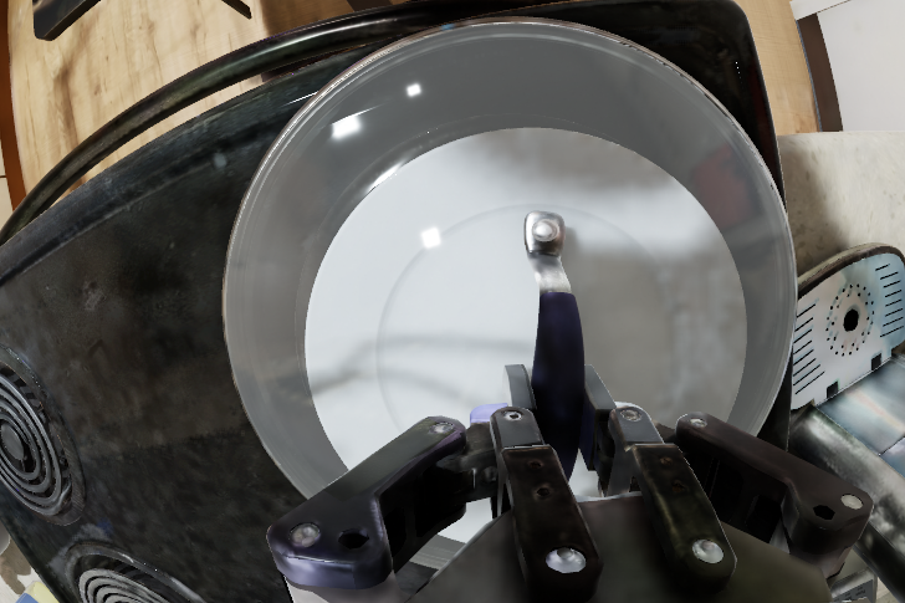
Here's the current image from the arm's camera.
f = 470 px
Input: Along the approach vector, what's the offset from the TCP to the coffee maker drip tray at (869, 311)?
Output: about 10.3 cm
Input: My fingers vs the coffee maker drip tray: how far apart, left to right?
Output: right 27.6 cm
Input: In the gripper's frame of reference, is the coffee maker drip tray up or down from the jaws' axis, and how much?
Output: up 0.8 cm
